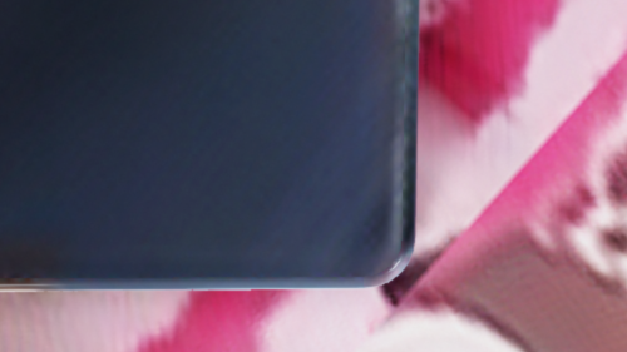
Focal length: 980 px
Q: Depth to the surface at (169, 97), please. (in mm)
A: 165 mm
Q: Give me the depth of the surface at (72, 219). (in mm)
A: 166 mm
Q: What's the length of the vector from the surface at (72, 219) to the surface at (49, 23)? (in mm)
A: 32 mm
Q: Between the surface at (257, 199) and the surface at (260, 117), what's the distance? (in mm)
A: 14 mm
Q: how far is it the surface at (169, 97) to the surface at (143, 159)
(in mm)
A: 11 mm
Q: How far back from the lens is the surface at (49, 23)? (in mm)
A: 163 mm
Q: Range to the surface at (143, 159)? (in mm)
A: 166 mm
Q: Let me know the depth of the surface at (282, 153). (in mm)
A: 166 mm
